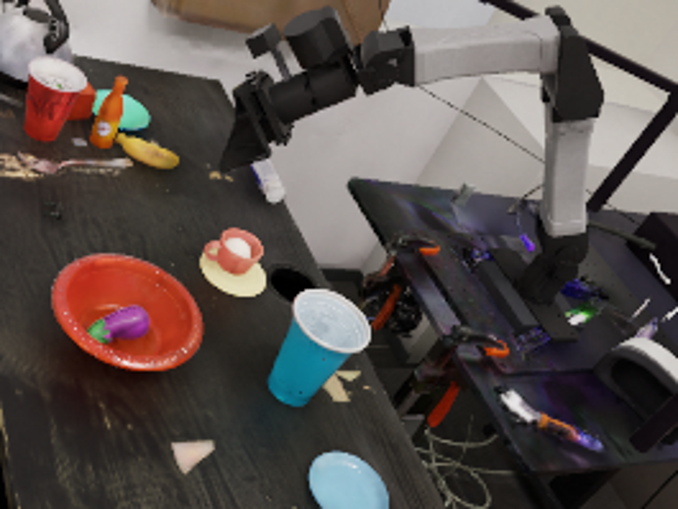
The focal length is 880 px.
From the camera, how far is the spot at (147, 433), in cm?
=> Around 93 centimeters.
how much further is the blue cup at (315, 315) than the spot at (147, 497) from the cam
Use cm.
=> Around 19 centimeters, I think.
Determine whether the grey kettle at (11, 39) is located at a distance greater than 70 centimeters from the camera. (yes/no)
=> yes
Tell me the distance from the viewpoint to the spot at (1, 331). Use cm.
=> Looks like 94 centimeters.
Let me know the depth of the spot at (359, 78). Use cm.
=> Roughly 112 centimeters from the viewpoint.
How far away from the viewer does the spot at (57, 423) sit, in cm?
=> That's 88 centimeters.
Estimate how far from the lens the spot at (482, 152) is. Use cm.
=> Somewhere near 225 centimeters.
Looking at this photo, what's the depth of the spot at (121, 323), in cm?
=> I'd estimate 98 centimeters.
